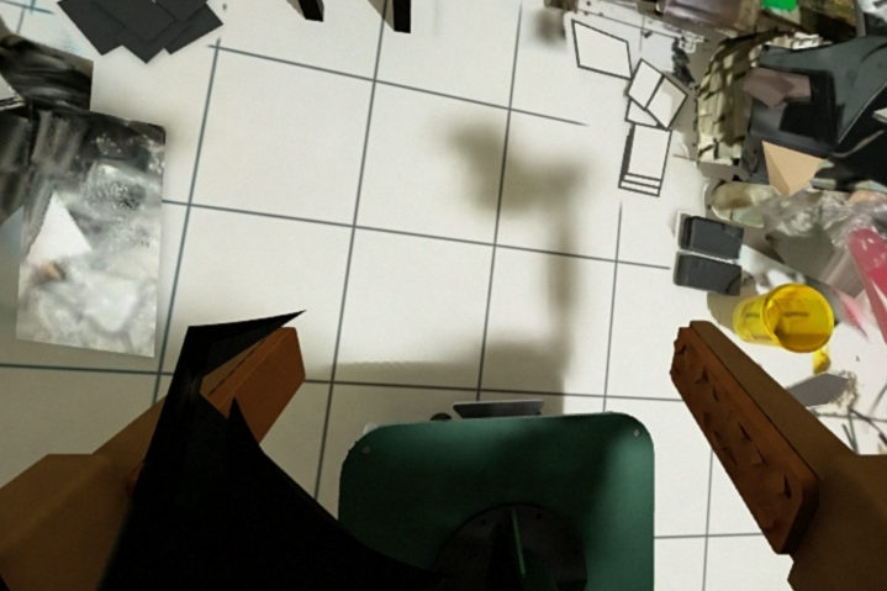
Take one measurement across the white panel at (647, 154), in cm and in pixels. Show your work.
True size ≈ 13.5 cm
Opposite edges: (643, 178), (653, 125)
Size in the image = √((653 - 643)² + (178 - 125)²) = 54 px
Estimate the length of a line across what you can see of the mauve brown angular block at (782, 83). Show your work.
True size ≈ 13.9 cm
Opposite edges: (742, 89), (809, 80)
Size in the image = √((809 - 742)² + (89 - 80)²) = 68 px
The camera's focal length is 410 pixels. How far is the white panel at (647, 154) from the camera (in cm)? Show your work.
Distance = focal length × true size / size in the image = 410 × 13.5 / 54 = 102.5 cm
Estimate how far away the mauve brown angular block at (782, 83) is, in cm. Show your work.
Distance = focal length × true size / size in the image = 410 × 13.9 / 68 = 83.8 cm
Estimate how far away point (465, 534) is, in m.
0.602
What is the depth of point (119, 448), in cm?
5.0
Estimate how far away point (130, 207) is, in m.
0.710
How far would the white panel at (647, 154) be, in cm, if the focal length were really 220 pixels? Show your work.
Distance = focal length × true size / size in the image = 220 × 13.5 / 54 = 55.0 cm
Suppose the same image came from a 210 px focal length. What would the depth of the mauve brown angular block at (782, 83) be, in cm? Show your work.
Distance = focal length × true size / size in the image = 210 × 13.9 / 68 = 42.9 cm
